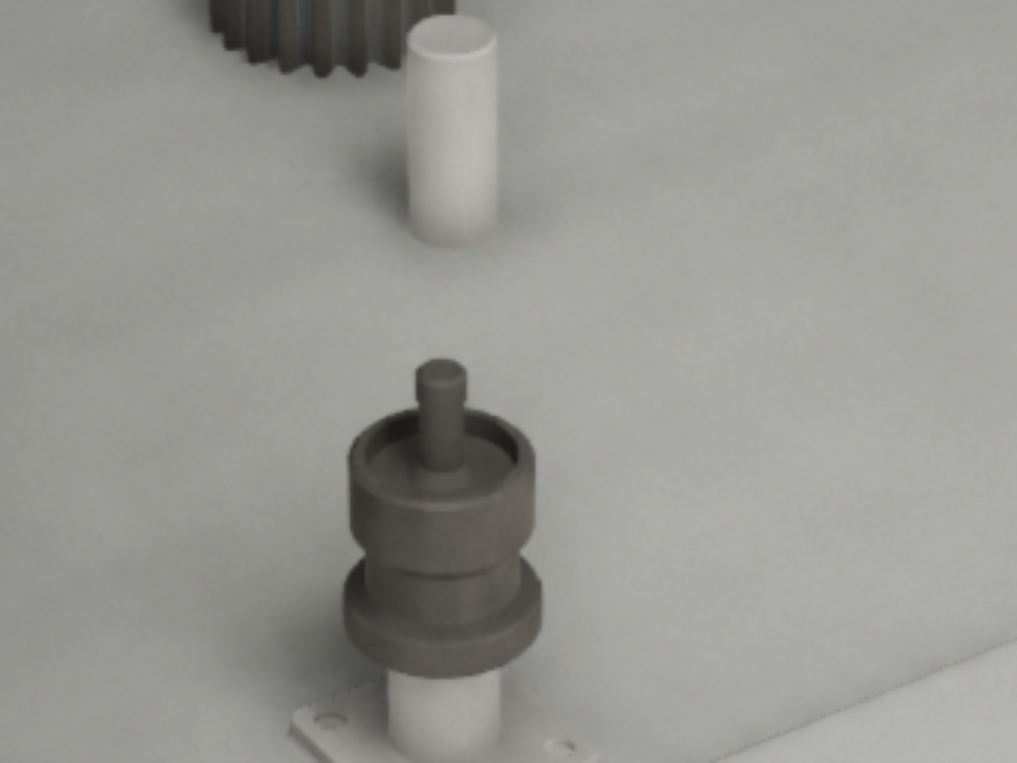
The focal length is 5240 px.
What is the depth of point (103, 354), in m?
0.436
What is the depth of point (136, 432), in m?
0.427
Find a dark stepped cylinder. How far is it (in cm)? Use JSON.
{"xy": [474, 495], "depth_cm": 37.4}
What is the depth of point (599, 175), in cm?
46.3
